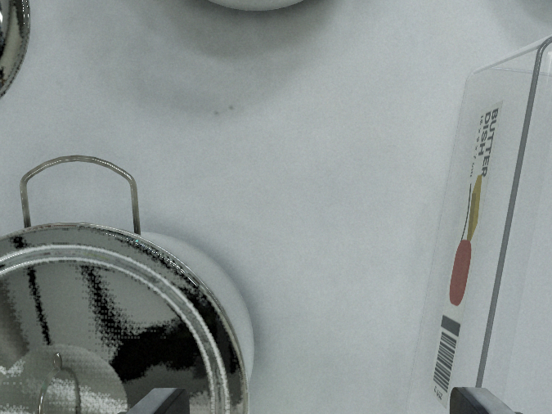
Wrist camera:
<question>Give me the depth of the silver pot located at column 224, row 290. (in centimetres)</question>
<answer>Its depth is about 20 cm.</answer>
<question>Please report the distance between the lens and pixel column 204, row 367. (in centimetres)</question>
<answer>17 cm, roughly.</answer>
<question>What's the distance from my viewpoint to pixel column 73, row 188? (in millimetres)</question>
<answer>Looks like 237 mm.</answer>
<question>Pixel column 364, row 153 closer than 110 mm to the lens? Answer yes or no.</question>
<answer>No.</answer>
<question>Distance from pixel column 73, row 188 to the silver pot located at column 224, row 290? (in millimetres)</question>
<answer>approx 78 mm</answer>
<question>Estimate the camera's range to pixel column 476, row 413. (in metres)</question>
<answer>Somewhere near 0.10 m.</answer>
